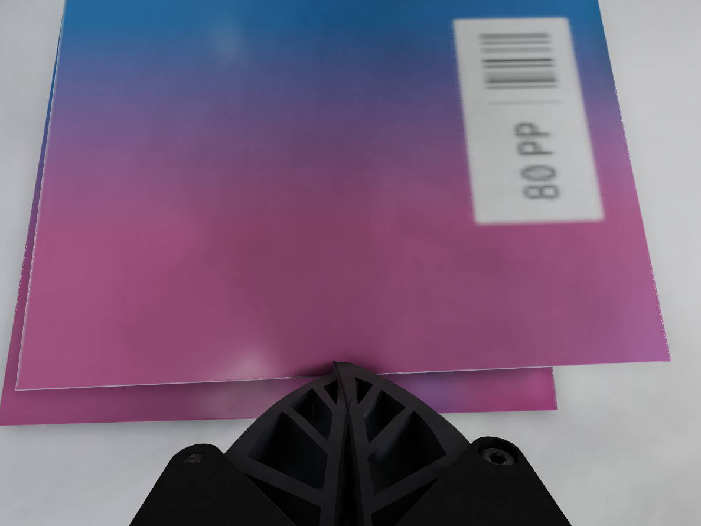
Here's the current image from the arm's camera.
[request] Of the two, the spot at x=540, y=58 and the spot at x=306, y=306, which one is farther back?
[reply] The spot at x=540, y=58.
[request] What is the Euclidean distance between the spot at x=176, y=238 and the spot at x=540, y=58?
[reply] 140 millimeters.
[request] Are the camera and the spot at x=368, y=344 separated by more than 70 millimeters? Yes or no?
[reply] Yes.
